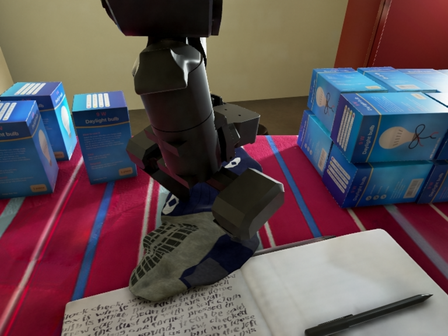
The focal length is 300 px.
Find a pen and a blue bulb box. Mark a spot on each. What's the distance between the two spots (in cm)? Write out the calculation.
Pen: pixel (256, 253), depth ≈ 33.3 cm
Blue bulb box: pixel (107, 138), depth ≈ 41.1 cm
Difference across the image ≈ 23.9 cm
Depth difference = 41.1 - 33.3 = 7.8 cm
Total distance = sqrt(difference across the image^2 + depth difference^2) = sqrt(23.9^2 + 7.8^2) = 25.1 cm
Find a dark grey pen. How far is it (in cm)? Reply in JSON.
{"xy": [410, 302], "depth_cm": 28.0}
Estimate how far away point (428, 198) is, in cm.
42.1
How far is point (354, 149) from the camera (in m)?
0.37
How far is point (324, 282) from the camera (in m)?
0.30
